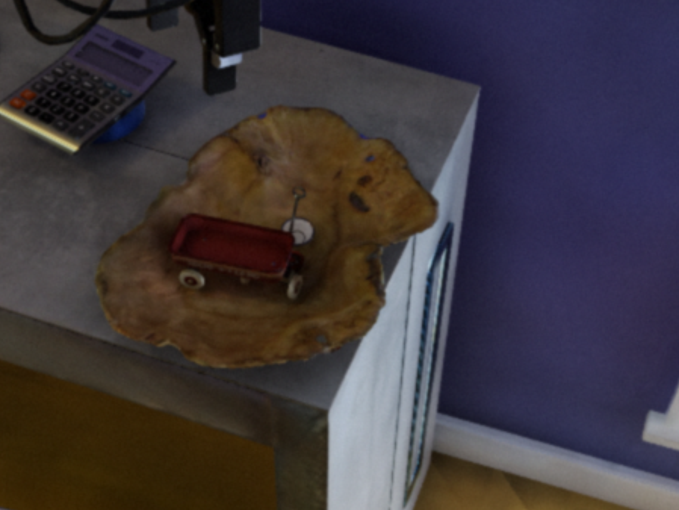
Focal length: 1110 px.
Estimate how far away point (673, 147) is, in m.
1.229
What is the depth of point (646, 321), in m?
1.440
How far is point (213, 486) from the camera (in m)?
1.682
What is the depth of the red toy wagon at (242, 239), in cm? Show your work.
Actual span ≈ 10.3 cm
Edge pixels: (171, 237), (294, 242)
Apparent span = √((294 − 171)² + (242 − 237)²) = 123 px
Depth = focal length × actual span / apparent span = 1110 × 10.3 / 123 = 93.0 cm
